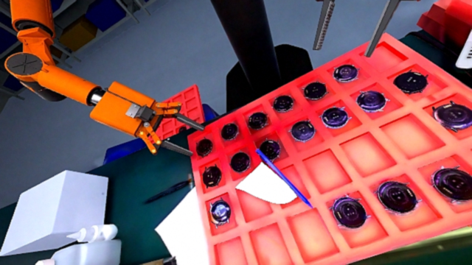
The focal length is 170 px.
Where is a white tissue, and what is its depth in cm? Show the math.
Position in the image: (266, 180)
Edge pixels: (249, 174), (279, 203)
Apparent size = sqrt((279 - 249)^2 + (203 - 174)^2) = 42 px
True size ≈ 7.3 cm
Distance = focal length * true size / apparent size = 170 * 7.3 / 42 = 29.5 cm
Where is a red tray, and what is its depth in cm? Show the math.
Position in the image: (379, 149)
Edge pixels: (197, 198), (442, 125)
Apparent size = sqrt((442 - 197)^2 + (198 - 125)^2) = 256 px
True size ≈ 42.5 cm
Distance = focal length * true size / apparent size = 170 * 42.5 / 256 = 28.2 cm
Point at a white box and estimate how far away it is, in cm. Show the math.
Position in the image: (78, 205)
Edge pixels: (37, 184), (68, 243)
Apparent size = sqrt((68 - 37)^2 + (243 - 184)^2) = 67 px
True size ≈ 16.6 cm
Distance = focal length * true size / apparent size = 170 * 16.6 / 67 = 42.1 cm
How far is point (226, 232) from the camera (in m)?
0.307
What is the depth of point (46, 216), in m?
0.375
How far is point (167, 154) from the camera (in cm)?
47.0
